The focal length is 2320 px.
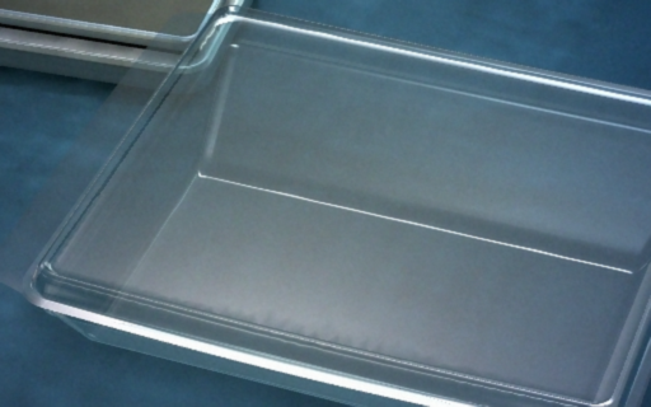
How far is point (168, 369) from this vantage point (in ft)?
1.767

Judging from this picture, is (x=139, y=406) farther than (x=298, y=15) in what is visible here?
No

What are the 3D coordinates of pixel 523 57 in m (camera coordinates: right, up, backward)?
(0.054, 0.040, -0.630)

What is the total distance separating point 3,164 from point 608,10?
0.572 feet

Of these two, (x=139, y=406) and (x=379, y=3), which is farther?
(x=379, y=3)

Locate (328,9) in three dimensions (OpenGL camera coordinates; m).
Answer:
(0.001, 0.054, -0.649)

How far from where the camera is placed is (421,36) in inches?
25.15

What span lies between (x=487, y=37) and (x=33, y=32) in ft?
0.406

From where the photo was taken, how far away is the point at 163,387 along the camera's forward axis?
1.752 ft

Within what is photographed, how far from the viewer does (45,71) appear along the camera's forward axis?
625 mm

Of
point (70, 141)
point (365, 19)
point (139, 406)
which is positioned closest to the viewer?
point (139, 406)

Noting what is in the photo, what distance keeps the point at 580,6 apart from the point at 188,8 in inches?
4.39

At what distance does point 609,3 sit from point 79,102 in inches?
5.95

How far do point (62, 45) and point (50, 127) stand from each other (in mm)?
25

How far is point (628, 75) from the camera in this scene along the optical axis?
0.623m

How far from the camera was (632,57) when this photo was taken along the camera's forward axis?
62.9 cm

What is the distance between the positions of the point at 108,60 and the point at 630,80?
0.139m

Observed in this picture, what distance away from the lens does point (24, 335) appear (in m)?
0.548

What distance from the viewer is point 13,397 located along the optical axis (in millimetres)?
532

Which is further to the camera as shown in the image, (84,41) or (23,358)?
(84,41)

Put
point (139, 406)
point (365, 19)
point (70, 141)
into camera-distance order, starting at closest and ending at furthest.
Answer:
point (139, 406) < point (70, 141) < point (365, 19)

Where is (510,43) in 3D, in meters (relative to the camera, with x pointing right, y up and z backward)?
(0.051, 0.044, -0.635)

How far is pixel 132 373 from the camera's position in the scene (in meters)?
0.538
